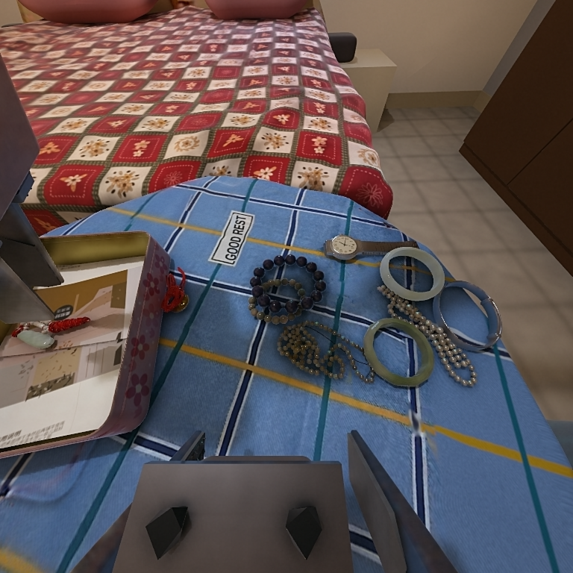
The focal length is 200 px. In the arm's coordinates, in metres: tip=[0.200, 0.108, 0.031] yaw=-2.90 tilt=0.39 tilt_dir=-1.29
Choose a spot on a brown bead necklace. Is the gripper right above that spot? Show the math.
Brown bead necklace: pixel (310, 351)
Where the gripper would land: (280, 438)
Gap right in the picture: about 0.030 m
Gap up in the picture: about 0.071 m
Picture right, in the arm's axes = (cos(yaw), sin(yaw)) = (cos(-2.90), sin(-2.90)) = (-0.971, -0.239)
Picture up, in the arm's axes = (-sin(yaw), cos(yaw)) = (0.239, -0.971)
Move = gap right * picture right + gap up * picture up = 0.030 * (-0.971, -0.239) + 0.071 * (0.239, -0.971) = (-0.012, -0.076) m
Goal = tip + move = (0.200, 0.108) + (-0.012, -0.076) = (0.188, 0.032) m
Length of the move = sqrt((-0.012)^2 + (-0.076)^2) = 0.077 m
Lined up (within 0.02 m)? 0.077 >= 0.02, so no
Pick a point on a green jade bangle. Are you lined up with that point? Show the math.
Green jade bangle: pixel (406, 327)
Where the gripper would land: (280, 438)
Gap right in the picture: about 0.129 m
Gap up in the picture: about 0.095 m
Picture right, in the arm's axes = (cos(yaw), sin(yaw)) = (cos(-2.90), sin(-2.90)) = (-0.971, -0.239)
Picture up, in the arm's axes = (-sin(yaw), cos(yaw)) = (0.239, -0.971)
Move = gap right * picture right + gap up * picture up = 0.129 * (-0.971, -0.239) + 0.095 * (0.239, -0.971) = (-0.103, -0.123) m
Goal = tip + move = (0.200, 0.108) + (-0.103, -0.123) = (0.097, -0.015) m
Length of the move = sqrt((-0.103)^2 + (-0.123)^2) = 0.160 m
Lined up (within 0.02 m)? 0.160 >= 0.02, so no
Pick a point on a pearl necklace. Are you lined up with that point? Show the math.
Pearl necklace: pixel (442, 341)
Where the gripper would land: (280, 438)
Gap right in the picture: about 0.163 m
Gap up in the picture: about 0.080 m
Picture right, in the arm's axes = (cos(yaw), sin(yaw)) = (cos(-2.90), sin(-2.90)) = (-0.971, -0.239)
Picture up, in the arm's axes = (-sin(yaw), cos(yaw)) = (0.239, -0.971)
Move = gap right * picture right + gap up * picture up = 0.163 * (-0.971, -0.239) + 0.080 * (0.239, -0.971) = (-0.139, -0.117) m
Goal = tip + move = (0.200, 0.108) + (-0.139, -0.117) = (0.061, -0.009) m
Length of the move = sqrt((-0.139)^2 + (-0.117)^2) = 0.182 m
Lined up (within 0.02 m)? 0.182 >= 0.02, so no
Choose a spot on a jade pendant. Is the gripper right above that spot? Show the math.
Jade pendant: pixel (29, 339)
Where the gripper would land: (280, 438)
Gap right in the picture: about -0.255 m
Gap up in the picture: about 0.082 m
Picture right, in the arm's axes = (cos(yaw), sin(yaw)) = (cos(-2.90), sin(-2.90)) = (-0.971, -0.239)
Picture up, in the arm's axes = (-sin(yaw), cos(yaw)) = (0.239, -0.971)
Move = gap right * picture right + gap up * picture up = -0.255 * (-0.971, -0.239) + 0.082 * (0.239, -0.971) = (0.267, -0.019) m
Goal = tip + move = (0.200, 0.108) + (0.267, -0.019) = (0.467, 0.089) m
Length of the move = sqrt(0.267^2 + (-0.019)^2) = 0.268 m
Lined up (within 0.02 m)? 0.268 >= 0.02, so no
